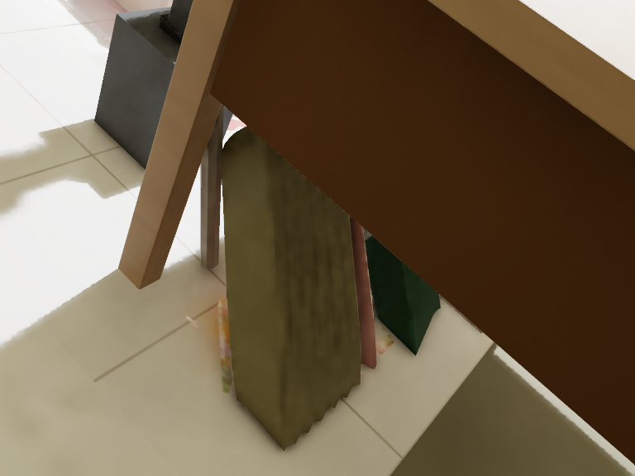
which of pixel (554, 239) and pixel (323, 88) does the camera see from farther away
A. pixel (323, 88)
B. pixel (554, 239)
A.

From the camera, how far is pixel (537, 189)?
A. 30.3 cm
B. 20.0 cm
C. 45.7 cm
C.

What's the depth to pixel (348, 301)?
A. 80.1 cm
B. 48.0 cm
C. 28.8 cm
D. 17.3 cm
A.

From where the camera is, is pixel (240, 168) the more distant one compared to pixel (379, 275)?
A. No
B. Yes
A.

